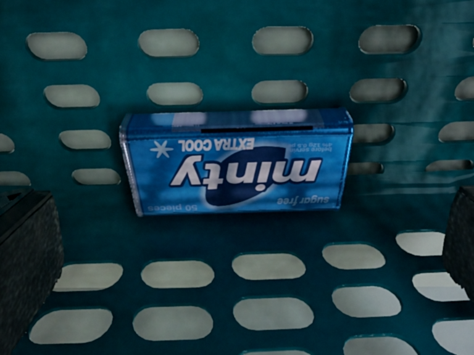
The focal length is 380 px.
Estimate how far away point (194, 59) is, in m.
0.128
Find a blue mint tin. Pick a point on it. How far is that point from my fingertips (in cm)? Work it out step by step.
Where the fingertips would meet: at (255, 226), depth ~ 9.3 cm
Blue mint tin: at (231, 174), depth ~ 13.5 cm
Ahead = object depth - fingertip depth = 13.5 - 9.3 = 4.2 cm
Right of the fingertips ~ -0.6 cm
Down from the fingertips ~ -1.3 cm
Straight-line distance = sqrt(ahead**2 + right**2 + down**2) = sqrt(4.2**2 + (-0.6)**2 + (-1.3)**2) = 4.4 cm
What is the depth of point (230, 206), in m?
0.144
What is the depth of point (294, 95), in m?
0.139
